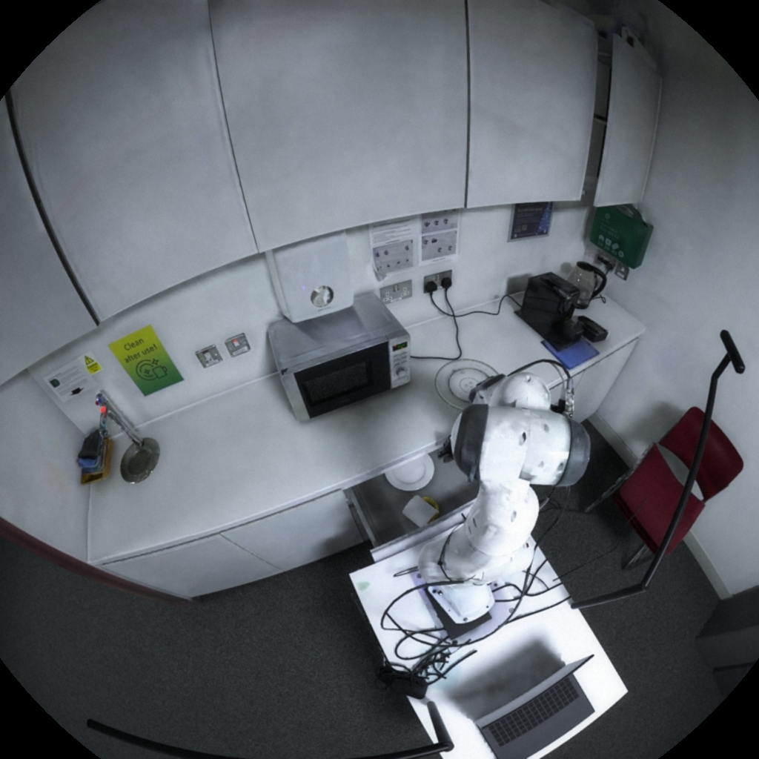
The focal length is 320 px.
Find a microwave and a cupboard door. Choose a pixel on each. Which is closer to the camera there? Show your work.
Microwave: at (325, 372), depth ≈ 101.7 cm
Cupboard door: at (630, 143), depth ≈ 78.8 cm
Depths: 78.8 < 101.7
Closer to the camera: cupboard door
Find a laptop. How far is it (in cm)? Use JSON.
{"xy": [550, 703], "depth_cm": 51.3}
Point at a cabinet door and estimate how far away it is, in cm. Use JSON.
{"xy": [136, 121], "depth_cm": 36.1}
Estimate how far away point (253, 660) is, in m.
1.17
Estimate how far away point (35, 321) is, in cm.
46.8
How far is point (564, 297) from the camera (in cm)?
118.7
